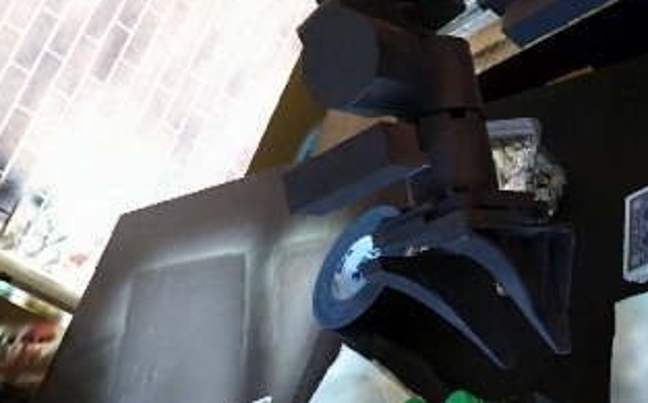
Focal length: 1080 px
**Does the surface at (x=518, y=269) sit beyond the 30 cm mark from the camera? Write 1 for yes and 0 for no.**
1

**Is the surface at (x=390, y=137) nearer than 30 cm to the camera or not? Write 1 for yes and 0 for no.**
0

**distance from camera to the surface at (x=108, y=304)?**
194.9 cm

